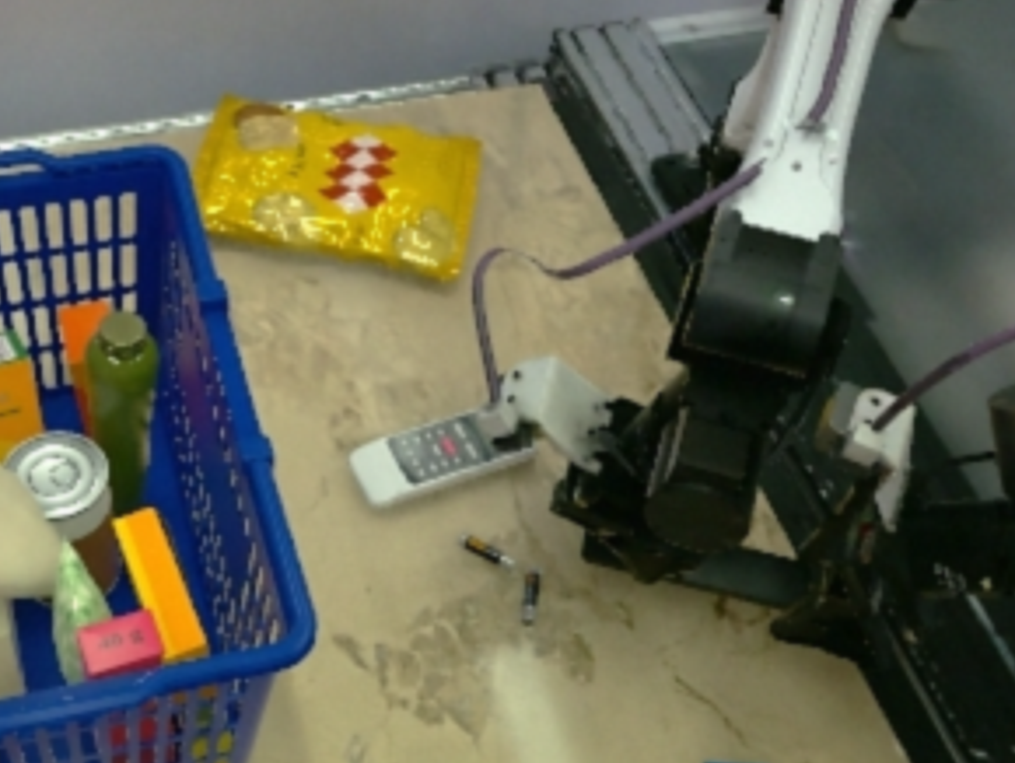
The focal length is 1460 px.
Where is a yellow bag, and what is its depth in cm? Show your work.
Pixel: (404, 225)
Endpoints: (196, 160), (472, 210)
Size in pixels = √((472 - 196)² + (210 - 160)²) = 280 px
Real size ≈ 23.4 cm
Distance = focal length · real size / size in pixels = 1460 · 23.4 / 280 = 122.0 cm
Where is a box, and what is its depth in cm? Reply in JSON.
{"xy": [141, 526], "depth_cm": 83.5}
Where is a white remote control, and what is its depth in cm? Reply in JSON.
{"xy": [418, 460], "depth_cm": 105.1}
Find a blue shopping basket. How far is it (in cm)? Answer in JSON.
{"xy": [187, 292], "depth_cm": 92.5}
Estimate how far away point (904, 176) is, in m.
1.29
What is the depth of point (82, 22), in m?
1.25
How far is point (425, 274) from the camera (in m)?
1.17
